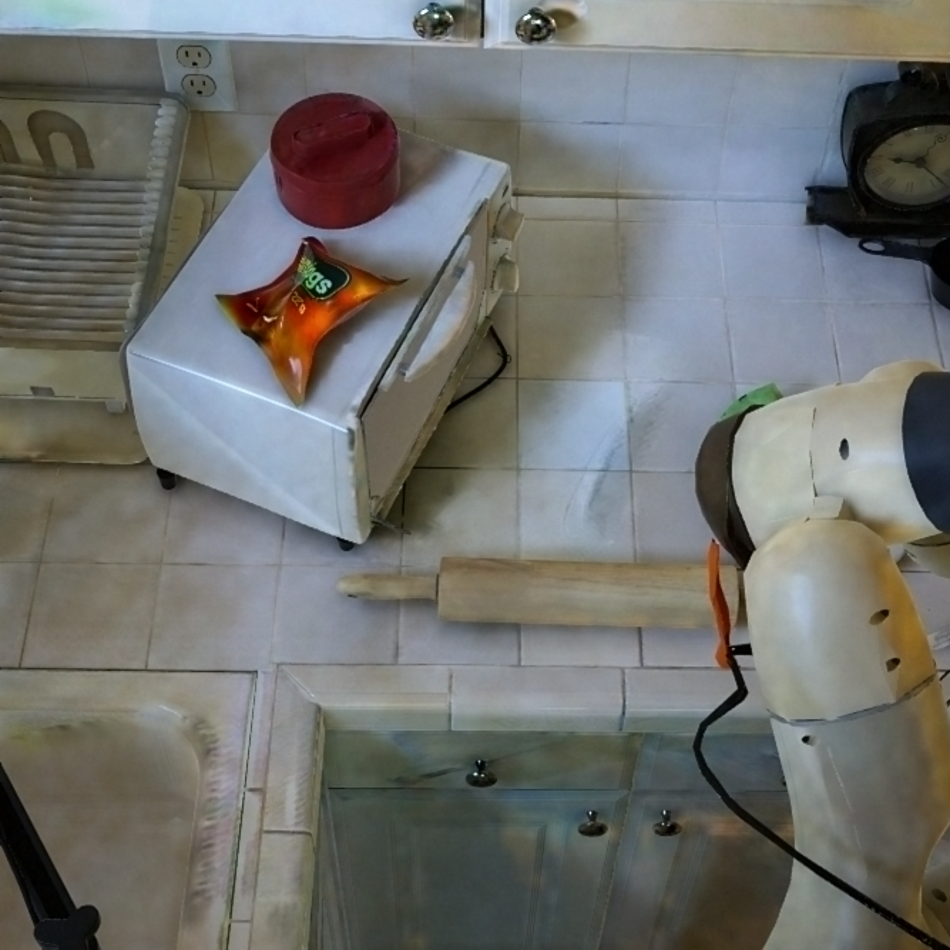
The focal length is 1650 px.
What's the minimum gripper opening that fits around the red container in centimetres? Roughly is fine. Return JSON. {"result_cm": 12}
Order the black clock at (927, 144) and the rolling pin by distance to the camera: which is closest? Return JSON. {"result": "rolling pin"}
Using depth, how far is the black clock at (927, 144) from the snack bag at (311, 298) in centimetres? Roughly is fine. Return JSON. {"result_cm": 70}
